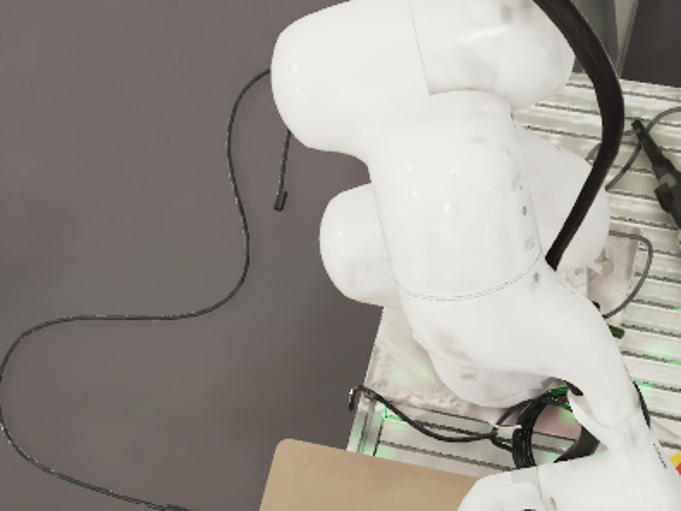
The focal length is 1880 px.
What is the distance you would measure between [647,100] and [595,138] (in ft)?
0.23

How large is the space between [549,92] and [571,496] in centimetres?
32.2

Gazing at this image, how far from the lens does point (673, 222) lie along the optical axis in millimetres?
2053

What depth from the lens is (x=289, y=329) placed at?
2906mm

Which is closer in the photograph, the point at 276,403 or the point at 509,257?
the point at 509,257

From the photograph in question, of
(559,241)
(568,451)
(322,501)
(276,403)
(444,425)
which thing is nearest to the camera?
(559,241)

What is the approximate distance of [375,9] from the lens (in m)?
1.36

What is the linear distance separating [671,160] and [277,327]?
0.97 meters

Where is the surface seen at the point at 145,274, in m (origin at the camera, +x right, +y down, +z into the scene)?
(-0.310, 0.030, 2.982)

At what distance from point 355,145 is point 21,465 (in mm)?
1661

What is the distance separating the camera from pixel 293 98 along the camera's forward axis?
1.36m

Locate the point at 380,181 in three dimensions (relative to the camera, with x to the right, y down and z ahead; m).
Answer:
(0.028, -0.052, 1.339)

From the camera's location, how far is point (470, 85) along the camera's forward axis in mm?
1353

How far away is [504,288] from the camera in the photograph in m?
1.35

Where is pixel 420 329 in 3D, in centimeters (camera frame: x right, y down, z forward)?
(5.8, 5.4, 138.2)

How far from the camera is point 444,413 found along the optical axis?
201.4 centimetres

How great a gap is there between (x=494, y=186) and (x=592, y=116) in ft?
2.70

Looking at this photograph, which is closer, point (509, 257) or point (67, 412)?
point (509, 257)

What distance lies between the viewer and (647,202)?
2067mm

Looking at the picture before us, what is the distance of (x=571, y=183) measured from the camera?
1.63m

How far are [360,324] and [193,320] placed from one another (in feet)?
0.87

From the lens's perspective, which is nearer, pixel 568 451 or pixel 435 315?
pixel 435 315

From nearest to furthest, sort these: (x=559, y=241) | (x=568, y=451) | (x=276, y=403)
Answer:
1. (x=559, y=241)
2. (x=568, y=451)
3. (x=276, y=403)
